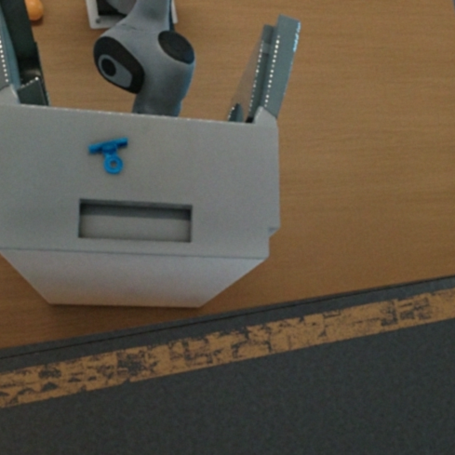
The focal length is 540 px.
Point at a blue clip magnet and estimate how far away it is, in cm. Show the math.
Pixel: (111, 157)
Endpoints: (107, 141), (114, 173)
Span in the image = sqrt((114 - 107)^2 + (173 - 141)^2) = 33 px
Actual span ≈ 4.2 cm
Depth = focal length * actual span / span in the image = 540 * 4.2 / 33 = 68.7 cm
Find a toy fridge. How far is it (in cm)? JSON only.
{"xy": [201, 235], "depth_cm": 71.0}
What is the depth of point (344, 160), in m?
1.41
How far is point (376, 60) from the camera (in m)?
1.49
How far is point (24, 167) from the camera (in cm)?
68.5
